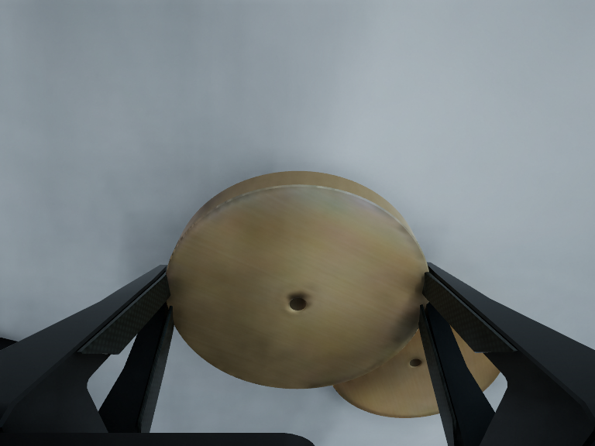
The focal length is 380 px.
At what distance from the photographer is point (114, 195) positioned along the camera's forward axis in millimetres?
164

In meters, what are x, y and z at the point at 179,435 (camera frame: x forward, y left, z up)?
(0.059, 0.018, -0.033)

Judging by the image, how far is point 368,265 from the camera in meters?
0.124

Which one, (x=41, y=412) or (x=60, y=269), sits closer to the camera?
(x=41, y=412)

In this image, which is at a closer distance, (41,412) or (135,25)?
(41,412)

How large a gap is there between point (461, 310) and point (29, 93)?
0.544 feet

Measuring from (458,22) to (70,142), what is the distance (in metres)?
0.151

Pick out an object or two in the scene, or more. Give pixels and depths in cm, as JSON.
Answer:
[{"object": "light wooden disc", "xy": [309, 275], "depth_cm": 12.6}]

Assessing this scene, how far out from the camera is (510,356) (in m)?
0.084

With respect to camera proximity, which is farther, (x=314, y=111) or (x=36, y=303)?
(x=36, y=303)

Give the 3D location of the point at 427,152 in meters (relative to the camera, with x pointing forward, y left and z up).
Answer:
(0.153, -0.052, 0.028)

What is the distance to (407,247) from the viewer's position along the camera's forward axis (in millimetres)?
121

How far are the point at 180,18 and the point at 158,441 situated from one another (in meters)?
0.127

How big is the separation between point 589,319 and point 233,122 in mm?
200

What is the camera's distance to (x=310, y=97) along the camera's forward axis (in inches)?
5.63

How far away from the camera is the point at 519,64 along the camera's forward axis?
0.136 metres

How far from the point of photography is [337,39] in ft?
0.437

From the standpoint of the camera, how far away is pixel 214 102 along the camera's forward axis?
0.473ft
